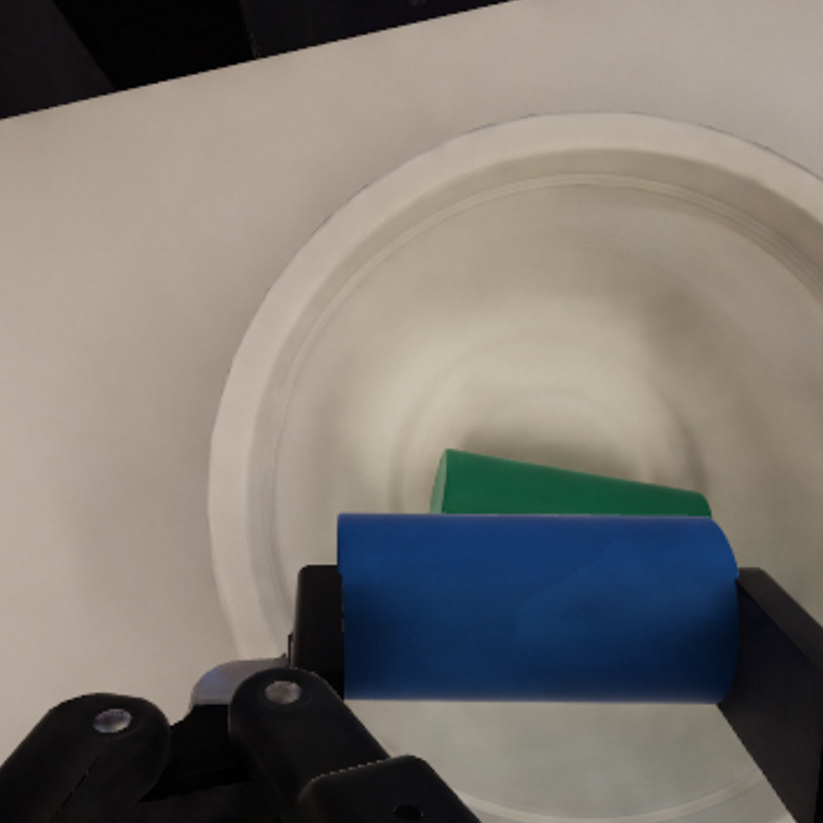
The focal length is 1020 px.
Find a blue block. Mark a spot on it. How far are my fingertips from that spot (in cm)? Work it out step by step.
Where the fingertips would meet: pixel (522, 604), depth ≈ 16.5 cm
Blue block: pixel (449, 575), depth ≈ 15.2 cm
Forward = object depth − fingertip depth = 15.2 − 16.5 = -1.3 cm
Right of the fingertips ≈ -1.3 cm
Down from the fingertips ≈ -0.7 cm
Distance = √(forward² + right² + down²) = √((-1.3)² + (-1.3)² + (-0.7)²) = 2.0 cm
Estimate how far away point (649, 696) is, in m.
0.155
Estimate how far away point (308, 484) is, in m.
0.238
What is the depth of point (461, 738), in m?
0.230
